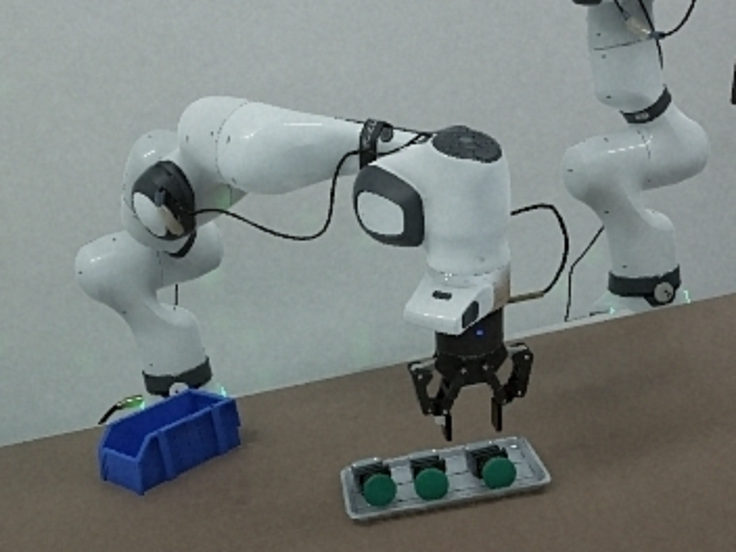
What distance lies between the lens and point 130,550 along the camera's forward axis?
1.145 metres

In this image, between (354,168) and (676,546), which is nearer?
(676,546)

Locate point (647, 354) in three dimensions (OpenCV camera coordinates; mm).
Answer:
(411, 117, 1503)

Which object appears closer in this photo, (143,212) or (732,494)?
(732,494)

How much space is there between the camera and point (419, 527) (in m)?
1.092

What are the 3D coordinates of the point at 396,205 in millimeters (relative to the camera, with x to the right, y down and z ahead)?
(28, -72, 1044)

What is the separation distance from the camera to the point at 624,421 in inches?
50.53

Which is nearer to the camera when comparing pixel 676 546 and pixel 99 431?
pixel 676 546

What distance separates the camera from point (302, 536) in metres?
1.115

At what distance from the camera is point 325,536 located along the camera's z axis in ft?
3.631

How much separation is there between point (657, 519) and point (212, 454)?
0.623m

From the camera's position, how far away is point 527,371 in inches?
44.76

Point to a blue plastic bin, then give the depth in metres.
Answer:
[157,435], 1.307 metres

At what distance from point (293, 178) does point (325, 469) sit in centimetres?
37.7

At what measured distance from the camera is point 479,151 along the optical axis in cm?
100.1

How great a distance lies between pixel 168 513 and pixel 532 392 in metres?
0.543

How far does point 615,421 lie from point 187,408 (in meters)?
0.608

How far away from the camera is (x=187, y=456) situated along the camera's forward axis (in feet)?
4.435
